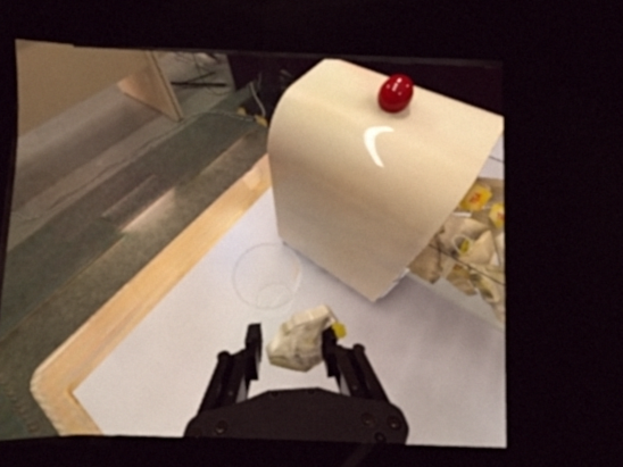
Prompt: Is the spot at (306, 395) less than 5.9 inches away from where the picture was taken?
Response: Yes.

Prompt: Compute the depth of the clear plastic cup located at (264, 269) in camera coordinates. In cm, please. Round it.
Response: 31

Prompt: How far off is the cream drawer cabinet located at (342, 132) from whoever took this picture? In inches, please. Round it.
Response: 8

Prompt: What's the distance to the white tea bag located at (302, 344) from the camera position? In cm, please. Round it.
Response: 15

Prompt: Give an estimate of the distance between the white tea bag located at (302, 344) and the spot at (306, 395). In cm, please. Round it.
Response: 4

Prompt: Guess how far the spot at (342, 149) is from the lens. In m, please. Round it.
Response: 0.20

